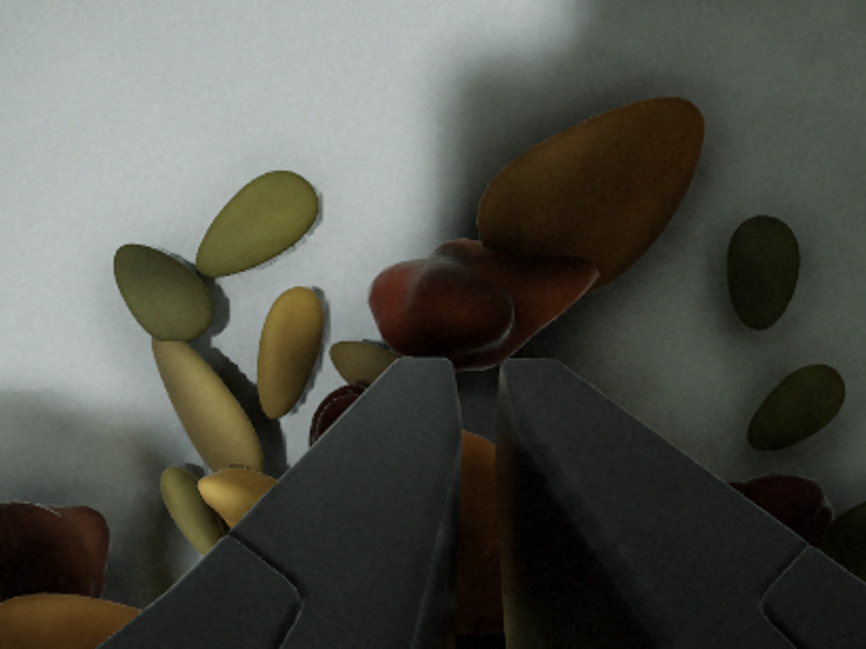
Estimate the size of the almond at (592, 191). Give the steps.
Physical span: about 1.8 cm
Endpoints: (530, 254), (685, 99)
Apparent span = sqrt((685 - 530)^2 + (254 - 99)^2) = 219 px
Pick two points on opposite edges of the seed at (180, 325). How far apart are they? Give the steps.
Physical span: about 2.1 cm
Endpoints: (142, 244), (247, 469)
Apparent span = sqrt((247 - 142)^2 + (469 - 244)^2) = 248 px
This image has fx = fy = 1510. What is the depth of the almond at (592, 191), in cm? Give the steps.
Depth = focal length * physical span / apparent span = 1510 * 1.8 / 219 = 12.4 cm
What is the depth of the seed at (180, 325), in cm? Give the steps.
Depth = focal length * physical span / apparent span = 1510 * 2.1 / 248 = 12.8 cm
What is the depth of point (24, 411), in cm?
12.8
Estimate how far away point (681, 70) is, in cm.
12.9
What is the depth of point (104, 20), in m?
0.13
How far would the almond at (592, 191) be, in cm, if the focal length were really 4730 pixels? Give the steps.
Depth = focal length * physical span / apparent span = 4730 * 1.8 / 219 = 38.9 cm
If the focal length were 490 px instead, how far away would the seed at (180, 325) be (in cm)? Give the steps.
Depth = focal length * physical span / apparent span = 490 * 2.1 / 248 = 4.1 cm
